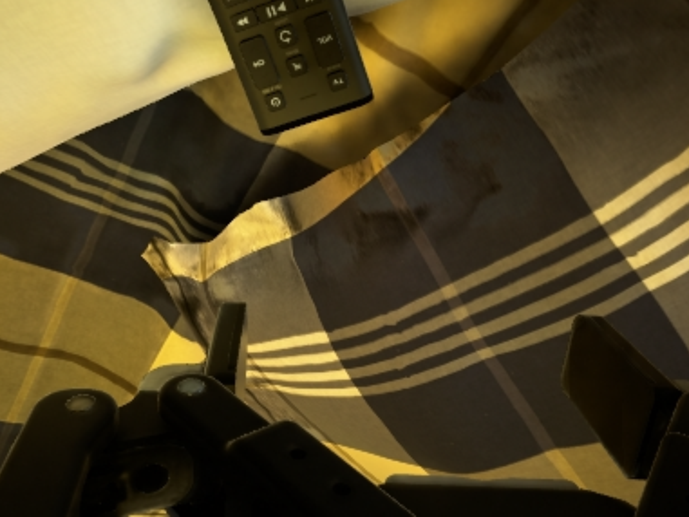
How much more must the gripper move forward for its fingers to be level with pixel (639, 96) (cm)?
Looks like 9.1 centimeters.
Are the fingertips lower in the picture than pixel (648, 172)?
Yes.
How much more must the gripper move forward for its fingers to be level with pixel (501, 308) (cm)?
Looks like 9.8 centimeters.
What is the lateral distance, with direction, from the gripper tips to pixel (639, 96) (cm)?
For pixel (639, 96): 10.2 centimeters right.
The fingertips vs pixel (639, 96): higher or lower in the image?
In the image, the fingertips appear lower than pixel (639, 96).
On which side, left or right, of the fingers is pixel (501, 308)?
Right, I think.
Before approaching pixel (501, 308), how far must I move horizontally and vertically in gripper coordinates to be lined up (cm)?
You'd move 6.3 centimeters right and 4.3 centimeters down.
